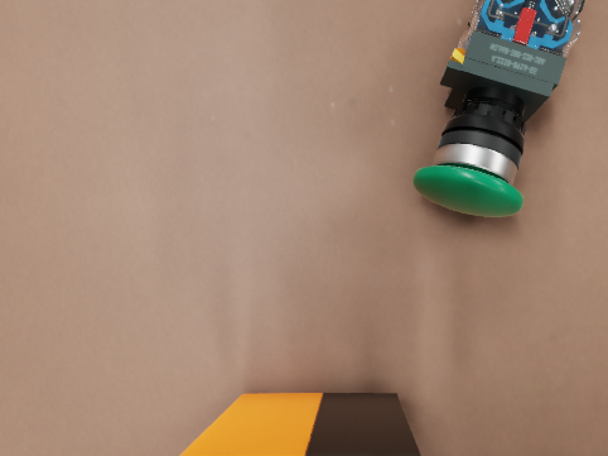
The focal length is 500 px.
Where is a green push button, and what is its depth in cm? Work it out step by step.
Position in the image: (497, 63)
Opposite edges: (443, 74), (541, 107)
Span in the image = √((541 − 443)² + (107 − 74)²) = 103 px
True span ≈ 3.6 cm
Depth = focal length × true span / span in the image = 500 × 3.6 / 103 = 17.5 cm
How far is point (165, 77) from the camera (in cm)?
20.4
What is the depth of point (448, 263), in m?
0.201
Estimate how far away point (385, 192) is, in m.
0.202
